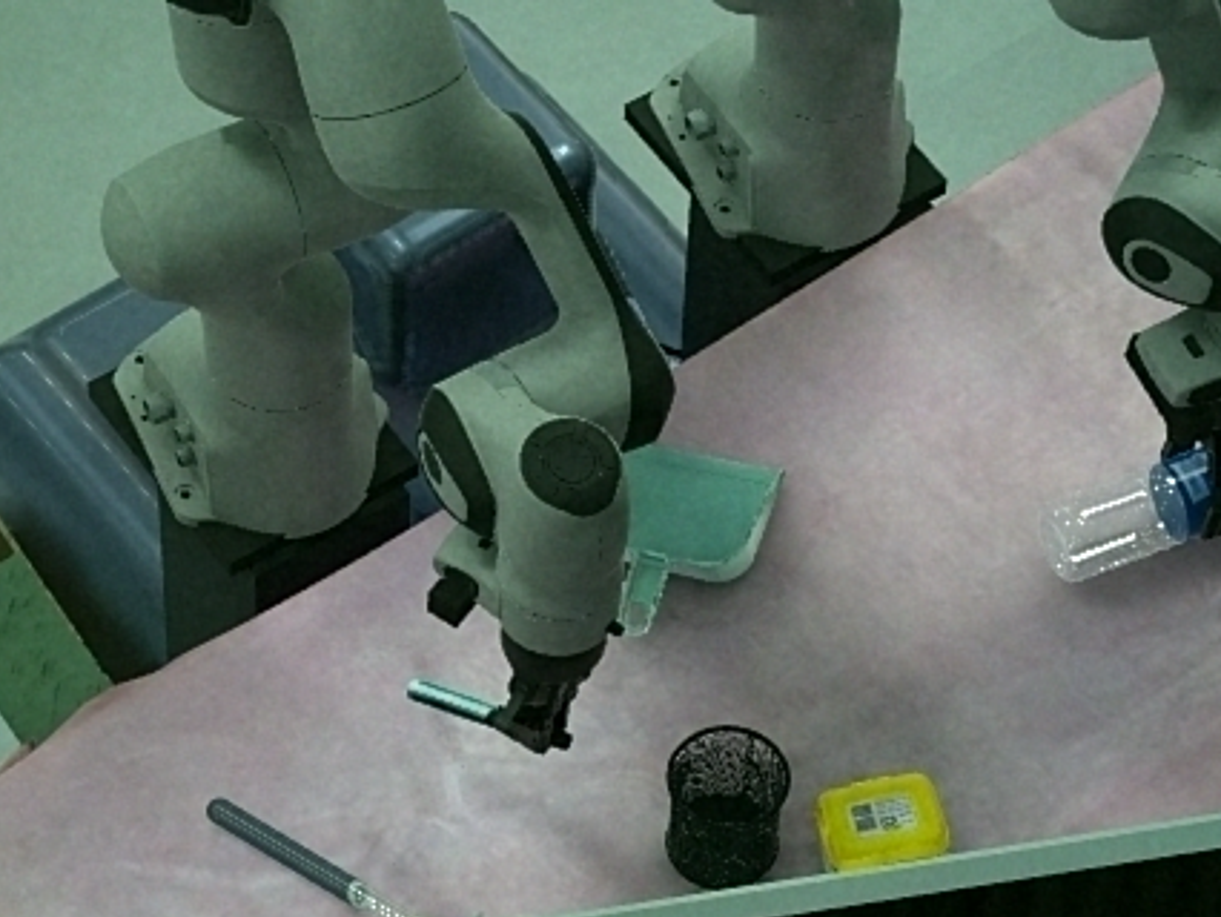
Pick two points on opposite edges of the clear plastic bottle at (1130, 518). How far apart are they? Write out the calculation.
Actual size ~ 6.2 cm
Edge pixels: (1116, 478), (1144, 555)
Size in the image = sqrt((1144 - 1116)**2 + (555 - 478)**2) = 82 px
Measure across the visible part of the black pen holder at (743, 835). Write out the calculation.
Actual size ~ 8.1 cm
Edge pixels: (670, 808), (778, 808)
Size in the image = 778 - 670 = 108 px
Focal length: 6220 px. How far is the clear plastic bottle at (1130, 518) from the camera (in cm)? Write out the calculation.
Depth = focal length * actual size / size in the image = 6220 * 6.2 / 82 = 470.3 cm
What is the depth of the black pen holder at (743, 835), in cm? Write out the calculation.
Depth = focal length * actual size / size in the image = 6220 * 8.1 / 108 = 466.5 cm
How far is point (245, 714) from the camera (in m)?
4.615
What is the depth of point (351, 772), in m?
4.591
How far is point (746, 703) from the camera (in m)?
4.642
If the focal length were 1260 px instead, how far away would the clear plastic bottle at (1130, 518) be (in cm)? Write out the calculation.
Depth = focal length * actual size / size in the image = 1260 * 6.2 / 82 = 95.3 cm
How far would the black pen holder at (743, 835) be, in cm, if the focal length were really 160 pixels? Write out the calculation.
Depth = focal length * actual size / size in the image = 160 * 8.1 / 108 = 12.0 cm
